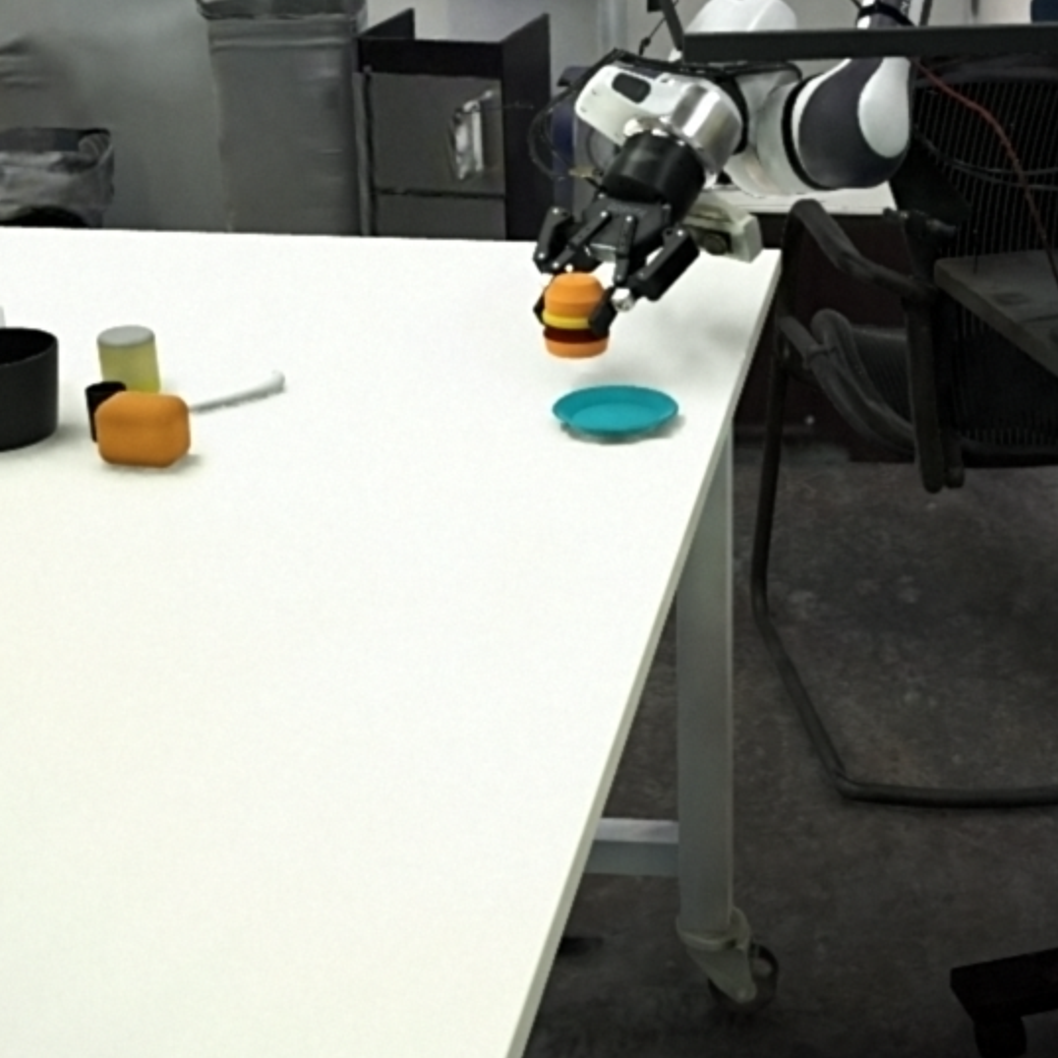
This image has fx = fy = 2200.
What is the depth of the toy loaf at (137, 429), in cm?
152.1
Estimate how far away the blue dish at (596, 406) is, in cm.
166.7
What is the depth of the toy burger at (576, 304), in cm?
174.0
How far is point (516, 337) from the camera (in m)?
1.882
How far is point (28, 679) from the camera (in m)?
1.276
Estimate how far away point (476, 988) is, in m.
0.995
